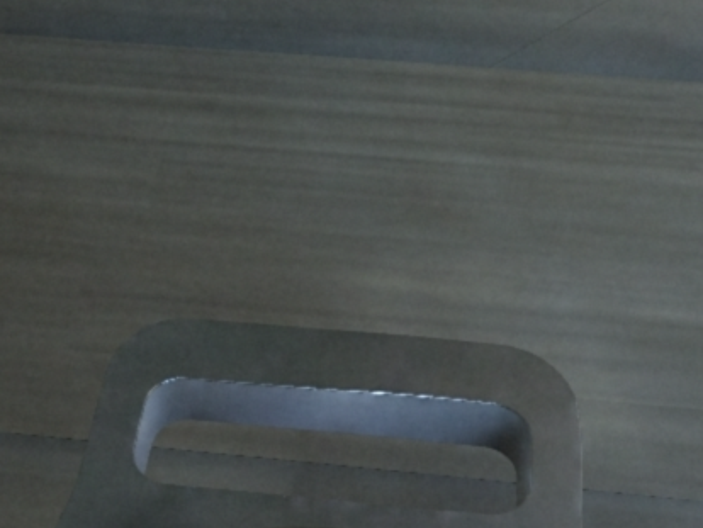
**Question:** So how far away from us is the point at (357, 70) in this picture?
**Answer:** Around 155.0 centimeters.

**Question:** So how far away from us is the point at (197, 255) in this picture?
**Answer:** Around 133.9 centimeters.

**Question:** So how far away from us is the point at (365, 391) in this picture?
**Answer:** Around 31.4 centimeters.

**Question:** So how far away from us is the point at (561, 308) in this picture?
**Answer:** Around 130.8 centimeters.

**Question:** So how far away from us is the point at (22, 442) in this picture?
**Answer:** Around 117.3 centimeters.

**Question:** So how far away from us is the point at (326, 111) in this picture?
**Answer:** Around 149.9 centimeters.

